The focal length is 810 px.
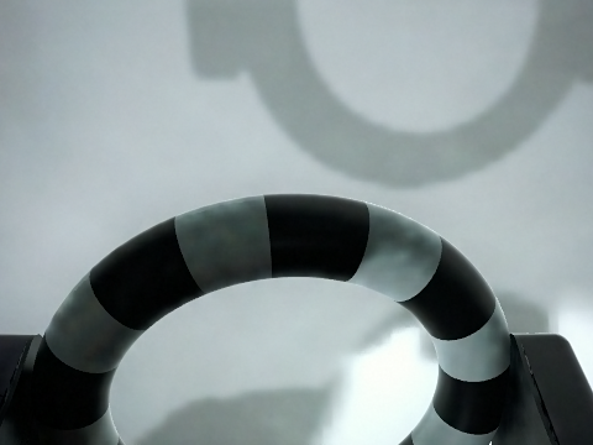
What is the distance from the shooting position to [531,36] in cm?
13.7

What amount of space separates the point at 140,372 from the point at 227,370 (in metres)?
0.019

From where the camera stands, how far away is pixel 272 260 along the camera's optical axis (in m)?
0.085

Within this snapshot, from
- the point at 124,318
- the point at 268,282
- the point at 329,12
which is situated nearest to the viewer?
the point at 124,318

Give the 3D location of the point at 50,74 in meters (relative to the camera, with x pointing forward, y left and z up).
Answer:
(0.141, 0.043, 0.026)

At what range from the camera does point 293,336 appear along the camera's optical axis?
0.553 feet

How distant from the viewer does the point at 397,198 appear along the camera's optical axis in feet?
0.500

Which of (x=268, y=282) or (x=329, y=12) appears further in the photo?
(x=268, y=282)

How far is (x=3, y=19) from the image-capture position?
0.136m

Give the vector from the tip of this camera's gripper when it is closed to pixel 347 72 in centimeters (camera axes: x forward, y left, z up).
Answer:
(3.0, -1.1, 4.6)

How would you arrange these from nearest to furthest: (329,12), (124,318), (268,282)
(124,318) < (329,12) < (268,282)

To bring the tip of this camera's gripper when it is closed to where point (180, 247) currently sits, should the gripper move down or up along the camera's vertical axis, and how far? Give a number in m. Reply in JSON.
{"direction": "up", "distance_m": 0.017}

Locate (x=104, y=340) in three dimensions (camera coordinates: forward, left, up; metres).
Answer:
(0.088, 0.021, -0.013)

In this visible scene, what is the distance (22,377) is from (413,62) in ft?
0.271

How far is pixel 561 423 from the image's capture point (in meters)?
0.086

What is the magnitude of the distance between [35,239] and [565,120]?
0.332 feet

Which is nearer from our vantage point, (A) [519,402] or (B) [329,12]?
(A) [519,402]

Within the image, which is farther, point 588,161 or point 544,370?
point 588,161

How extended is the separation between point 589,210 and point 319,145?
0.173ft

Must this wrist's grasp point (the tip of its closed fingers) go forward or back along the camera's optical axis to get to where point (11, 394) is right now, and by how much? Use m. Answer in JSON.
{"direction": "back", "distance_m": 0.020}

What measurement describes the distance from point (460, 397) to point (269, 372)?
0.251 ft

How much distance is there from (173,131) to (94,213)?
0.023 metres

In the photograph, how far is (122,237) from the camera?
0.514 feet

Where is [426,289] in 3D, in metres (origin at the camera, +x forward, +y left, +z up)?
(0.090, -0.014, -0.007)

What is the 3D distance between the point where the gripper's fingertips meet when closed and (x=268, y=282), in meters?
0.053

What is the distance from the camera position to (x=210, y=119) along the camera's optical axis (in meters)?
0.145

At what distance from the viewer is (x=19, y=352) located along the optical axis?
9.6cm
